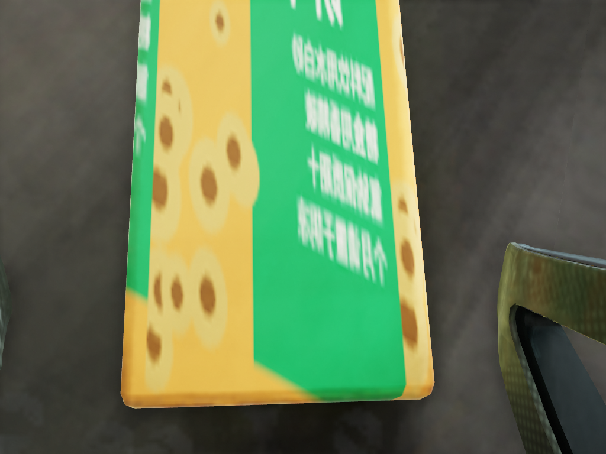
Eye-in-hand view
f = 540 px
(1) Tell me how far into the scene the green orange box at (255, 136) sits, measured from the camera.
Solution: 3.8 inches
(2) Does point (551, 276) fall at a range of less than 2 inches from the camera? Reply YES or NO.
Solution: NO
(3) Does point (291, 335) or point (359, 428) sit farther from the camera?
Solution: point (359, 428)
